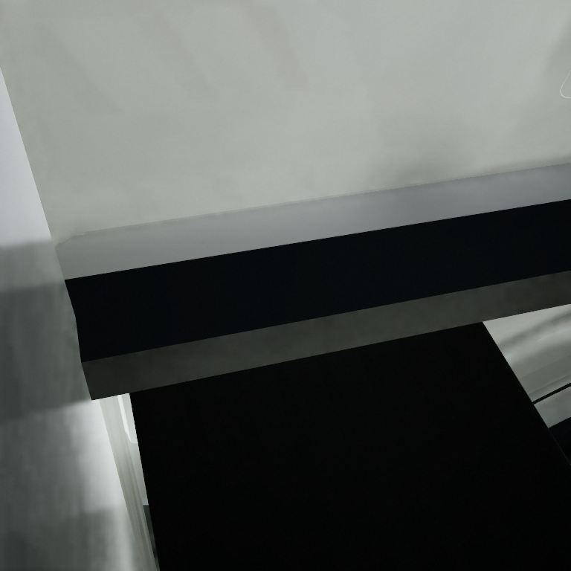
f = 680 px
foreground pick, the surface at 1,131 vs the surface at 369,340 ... the surface at 1,131
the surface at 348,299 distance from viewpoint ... 7.7 inches
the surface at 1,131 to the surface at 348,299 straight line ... 4.6 inches
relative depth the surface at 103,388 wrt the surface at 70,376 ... 1.9 inches
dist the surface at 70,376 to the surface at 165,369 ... 2.0 inches
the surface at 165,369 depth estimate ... 7.4 inches
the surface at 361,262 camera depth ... 8.1 inches
